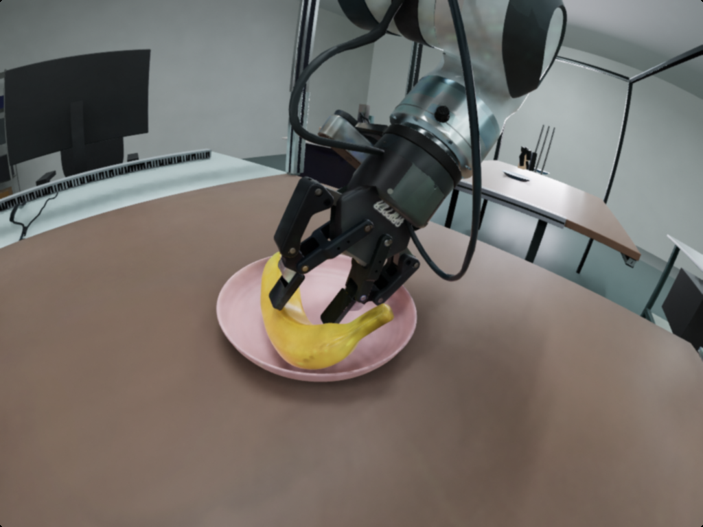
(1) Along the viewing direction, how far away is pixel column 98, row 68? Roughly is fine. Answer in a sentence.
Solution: It's about 65 cm away.
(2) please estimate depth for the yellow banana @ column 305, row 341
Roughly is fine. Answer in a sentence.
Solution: It's about 22 cm away.
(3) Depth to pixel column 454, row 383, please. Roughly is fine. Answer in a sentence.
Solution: I'd say 25 cm.
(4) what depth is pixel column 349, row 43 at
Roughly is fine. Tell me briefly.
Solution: Close to 17 cm.
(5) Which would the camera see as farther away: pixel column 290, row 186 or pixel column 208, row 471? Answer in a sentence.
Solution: Pixel column 290, row 186 is further.
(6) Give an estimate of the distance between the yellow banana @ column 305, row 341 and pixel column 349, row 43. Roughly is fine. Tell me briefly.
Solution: roughly 21 cm
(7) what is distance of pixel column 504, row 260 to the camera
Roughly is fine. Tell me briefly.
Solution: Close to 50 cm.
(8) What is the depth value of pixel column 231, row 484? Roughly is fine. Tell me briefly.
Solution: Roughly 15 cm from the viewpoint.
